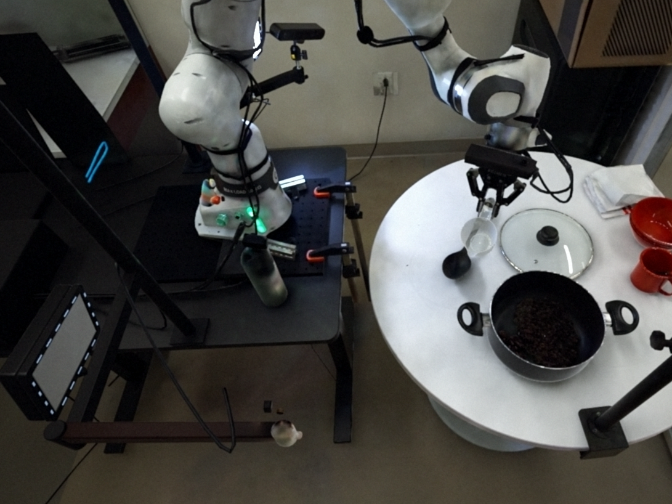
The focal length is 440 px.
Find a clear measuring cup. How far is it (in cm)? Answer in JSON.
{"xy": [483, 228], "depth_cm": 107.8}
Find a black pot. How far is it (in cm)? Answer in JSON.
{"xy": [590, 342], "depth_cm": 100.9}
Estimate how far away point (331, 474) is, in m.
1.569
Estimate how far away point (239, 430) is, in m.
0.581
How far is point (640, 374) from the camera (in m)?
0.989
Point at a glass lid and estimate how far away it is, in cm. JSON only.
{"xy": [542, 251], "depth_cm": 115.7}
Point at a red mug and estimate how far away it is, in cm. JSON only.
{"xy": [639, 275], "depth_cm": 108.4}
